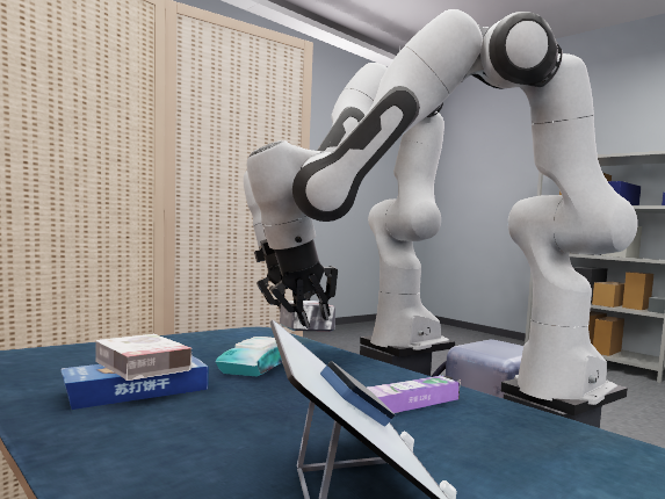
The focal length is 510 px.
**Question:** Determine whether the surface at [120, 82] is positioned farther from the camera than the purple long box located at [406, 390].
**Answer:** yes

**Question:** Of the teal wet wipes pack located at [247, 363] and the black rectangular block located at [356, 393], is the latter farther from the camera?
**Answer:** no

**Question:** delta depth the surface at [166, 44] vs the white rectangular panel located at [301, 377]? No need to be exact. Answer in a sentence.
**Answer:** The offset in depth of the surface at [166, 44] relative to the white rectangular panel located at [301, 377] is 1.33 m.

